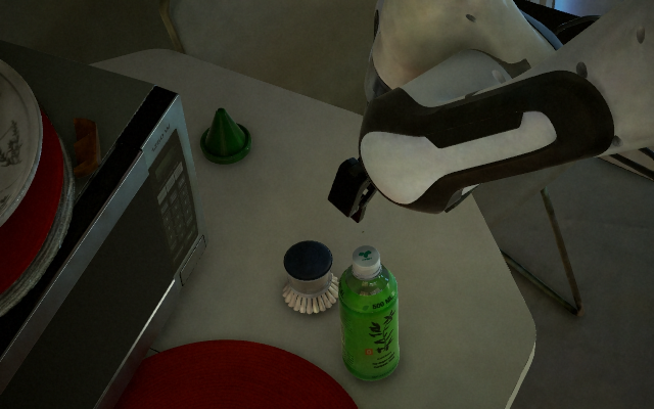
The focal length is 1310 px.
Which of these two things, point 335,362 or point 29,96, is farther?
point 335,362

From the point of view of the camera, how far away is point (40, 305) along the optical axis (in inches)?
49.96

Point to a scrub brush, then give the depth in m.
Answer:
(321, 290), 1.582 m

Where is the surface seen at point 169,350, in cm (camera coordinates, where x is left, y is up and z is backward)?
(19.0, -17.5, -157.9)

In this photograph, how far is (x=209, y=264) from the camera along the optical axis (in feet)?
5.448

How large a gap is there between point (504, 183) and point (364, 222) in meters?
0.413

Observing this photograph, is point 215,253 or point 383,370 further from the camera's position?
point 215,253

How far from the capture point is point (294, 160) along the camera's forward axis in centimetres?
176.3

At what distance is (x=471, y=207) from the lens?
1696 millimetres

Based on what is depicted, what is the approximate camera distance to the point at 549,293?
8.121 feet

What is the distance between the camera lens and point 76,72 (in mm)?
1456

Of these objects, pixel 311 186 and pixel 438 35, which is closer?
pixel 438 35

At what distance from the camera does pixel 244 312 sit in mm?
1612

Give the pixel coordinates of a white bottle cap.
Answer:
(369,259)

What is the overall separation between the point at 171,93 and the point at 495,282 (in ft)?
1.555

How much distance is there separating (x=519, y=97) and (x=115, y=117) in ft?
2.169

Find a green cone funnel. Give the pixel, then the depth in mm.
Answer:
[232,147], 1757 mm

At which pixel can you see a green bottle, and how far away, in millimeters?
(364,339), 1466 millimeters

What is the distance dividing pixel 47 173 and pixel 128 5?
90.7 centimetres

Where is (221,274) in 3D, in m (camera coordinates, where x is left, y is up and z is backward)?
(0.133, -0.088, -1.650)

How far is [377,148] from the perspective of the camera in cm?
97.8
